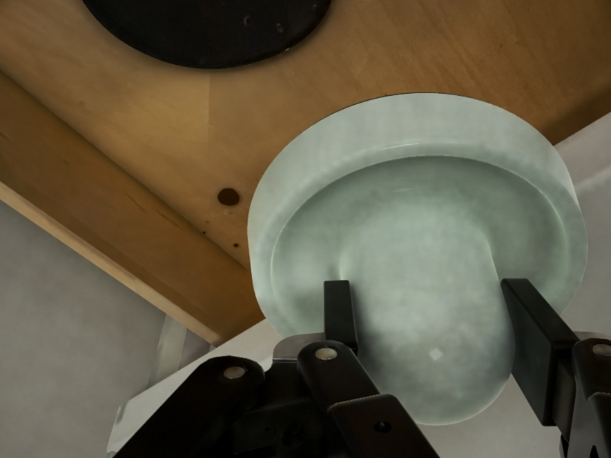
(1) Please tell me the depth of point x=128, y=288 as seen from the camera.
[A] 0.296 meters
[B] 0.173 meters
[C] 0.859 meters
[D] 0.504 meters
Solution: [D]
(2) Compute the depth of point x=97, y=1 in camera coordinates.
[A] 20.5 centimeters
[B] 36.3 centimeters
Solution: [B]
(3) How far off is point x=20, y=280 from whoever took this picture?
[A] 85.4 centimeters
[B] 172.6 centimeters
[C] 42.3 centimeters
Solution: [C]
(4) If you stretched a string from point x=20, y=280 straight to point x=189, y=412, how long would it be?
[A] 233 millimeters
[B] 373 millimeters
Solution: [B]
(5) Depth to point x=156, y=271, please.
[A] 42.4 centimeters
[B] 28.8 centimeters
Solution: [A]
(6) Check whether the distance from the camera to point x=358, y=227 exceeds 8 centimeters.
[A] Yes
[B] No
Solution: [A]
